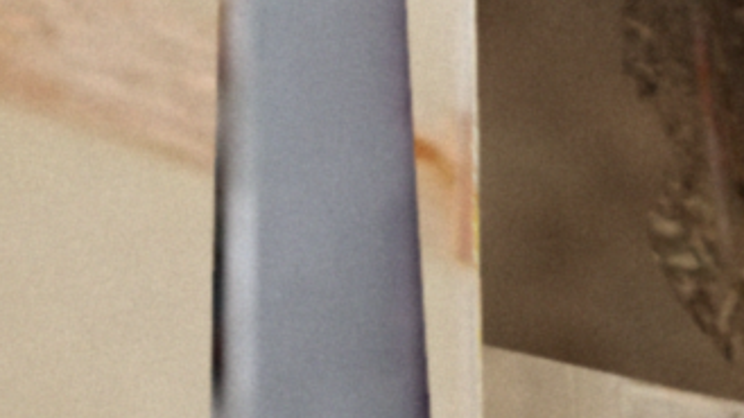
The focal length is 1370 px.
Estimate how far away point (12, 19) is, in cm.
29.1
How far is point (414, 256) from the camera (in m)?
0.120
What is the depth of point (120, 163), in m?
0.286
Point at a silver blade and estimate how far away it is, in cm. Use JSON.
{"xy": [338, 326], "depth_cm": 11.8}
